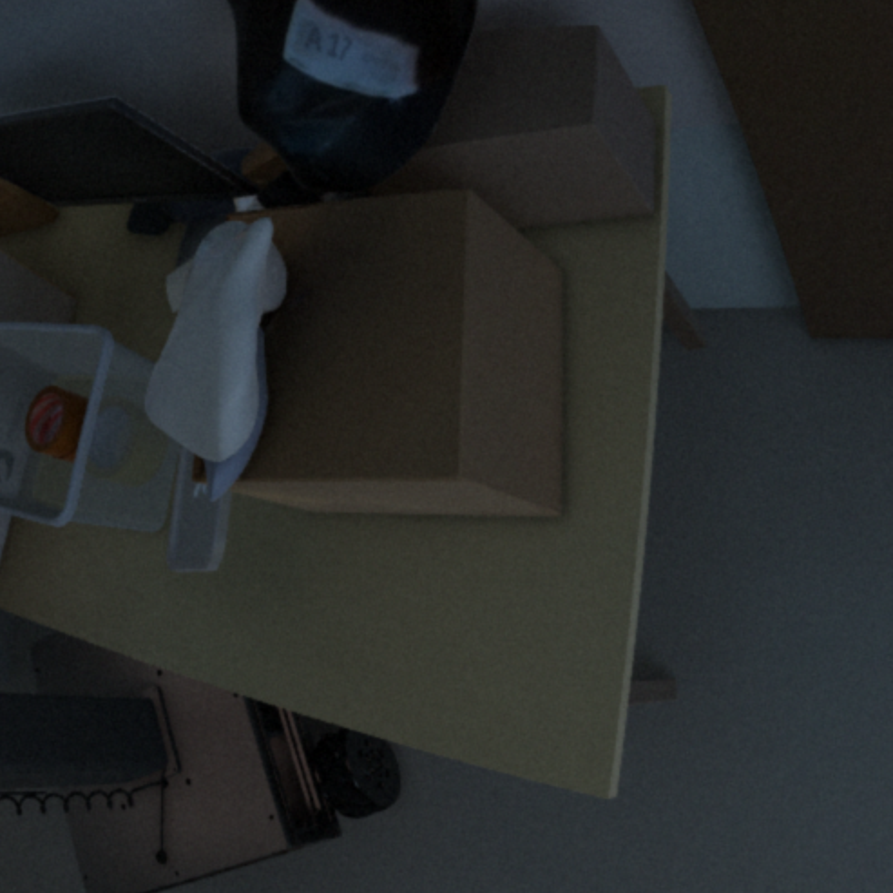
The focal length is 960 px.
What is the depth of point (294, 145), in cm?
91.2
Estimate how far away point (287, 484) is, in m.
0.934
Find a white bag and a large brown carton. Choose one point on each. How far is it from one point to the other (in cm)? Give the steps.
White bag: at (212, 339), depth ≈ 83.8 cm
Large brown carton: at (468, 383), depth ≈ 84.4 cm
Difference across the image ≈ 23.1 cm
Depth difference = 84.4 − 83.8 = 0.6 cm
Total distance = √(difference across the image² + depth difference²) = √(23.1² + 0.6²) = 23.1 cm
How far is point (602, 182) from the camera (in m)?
0.965
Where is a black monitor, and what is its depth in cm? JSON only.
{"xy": [76, 154], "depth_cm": 117.3}
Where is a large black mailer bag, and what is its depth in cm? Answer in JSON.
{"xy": [379, 2], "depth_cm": 78.3}
